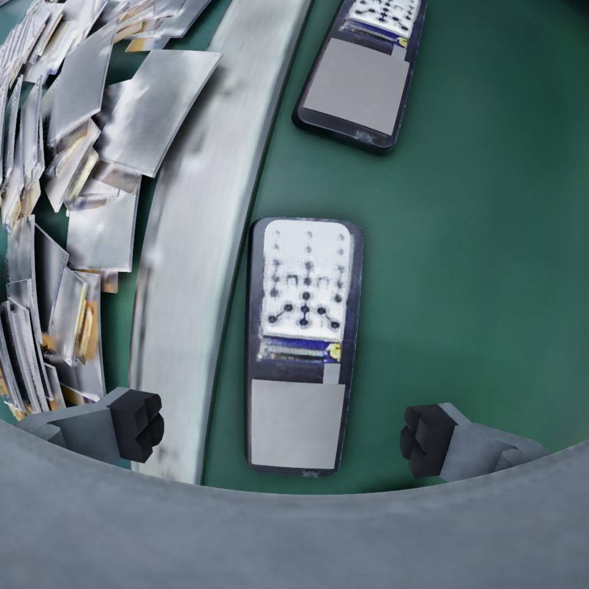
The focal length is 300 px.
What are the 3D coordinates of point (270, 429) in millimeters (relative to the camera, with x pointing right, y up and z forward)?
(-12, -65, 133)

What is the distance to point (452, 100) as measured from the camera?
0.405ft

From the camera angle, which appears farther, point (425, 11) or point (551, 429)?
point (551, 429)

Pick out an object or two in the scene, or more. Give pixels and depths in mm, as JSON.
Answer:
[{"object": "phone assembly", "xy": [288, 292], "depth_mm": 126}, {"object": "grey rectangular panel", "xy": [81, 87], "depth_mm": 101}]

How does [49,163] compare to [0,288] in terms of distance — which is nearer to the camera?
[49,163]

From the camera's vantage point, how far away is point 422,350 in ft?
0.453

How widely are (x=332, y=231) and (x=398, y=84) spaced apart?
8.5cm

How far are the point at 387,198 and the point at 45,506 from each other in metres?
0.152

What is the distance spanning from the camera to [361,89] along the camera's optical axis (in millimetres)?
115

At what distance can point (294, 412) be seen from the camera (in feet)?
0.432

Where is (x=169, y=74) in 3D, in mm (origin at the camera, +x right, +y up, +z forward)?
(-61, 109, 109)

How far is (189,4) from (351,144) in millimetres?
135

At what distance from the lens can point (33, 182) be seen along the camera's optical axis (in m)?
0.107

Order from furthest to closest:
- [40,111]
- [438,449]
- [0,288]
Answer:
1. [0,288]
2. [40,111]
3. [438,449]

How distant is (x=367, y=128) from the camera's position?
119 millimetres

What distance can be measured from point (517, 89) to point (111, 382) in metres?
0.306

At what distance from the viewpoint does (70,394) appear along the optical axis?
13.5 cm

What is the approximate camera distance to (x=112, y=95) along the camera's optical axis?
0.382 ft
